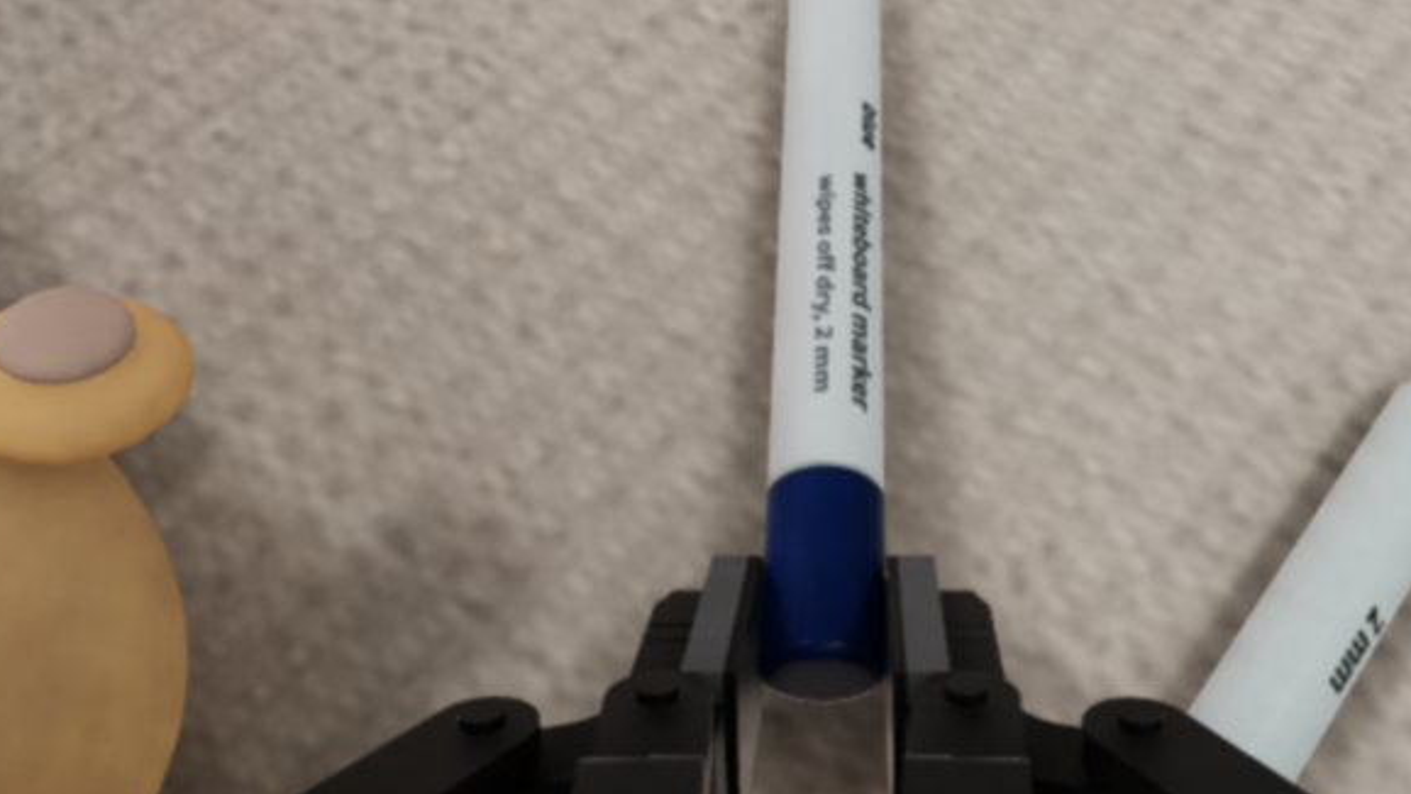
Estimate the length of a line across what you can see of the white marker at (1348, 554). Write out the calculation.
Actual size ≈ 1.7 cm
Opposite edges: (1306, 527), (1407, 593)
Size in pixels = √((1407 − 1306)² + (593 − 527)²) = 121 px
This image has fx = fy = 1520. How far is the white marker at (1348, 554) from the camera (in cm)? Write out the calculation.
Depth = focal length × actual size / size in pixels = 1520 × 1.7 / 121 = 21.4 cm
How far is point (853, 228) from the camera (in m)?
0.24
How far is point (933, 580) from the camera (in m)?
0.20
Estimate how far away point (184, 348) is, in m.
0.19
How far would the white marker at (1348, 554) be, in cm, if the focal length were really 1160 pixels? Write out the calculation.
Depth = focal length × actual size / size in pixels = 1160 × 1.7 / 121 = 16.3 cm
